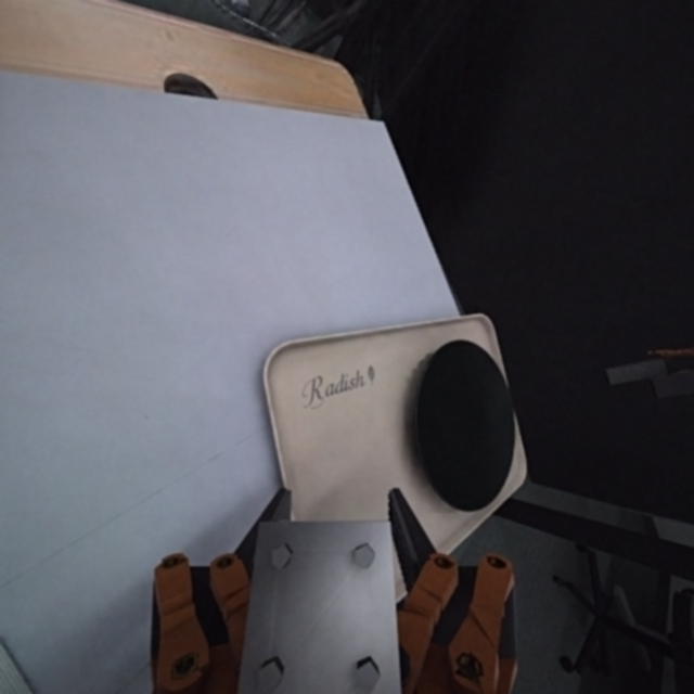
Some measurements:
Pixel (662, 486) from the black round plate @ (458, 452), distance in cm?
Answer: 118 centimetres.
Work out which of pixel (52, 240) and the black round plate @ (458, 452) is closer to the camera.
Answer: Pixel (52, 240).
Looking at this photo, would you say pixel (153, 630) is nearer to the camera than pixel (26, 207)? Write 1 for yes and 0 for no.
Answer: 1
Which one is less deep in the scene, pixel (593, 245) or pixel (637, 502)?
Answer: Pixel (593, 245).
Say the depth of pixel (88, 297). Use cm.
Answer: 19 centimetres.
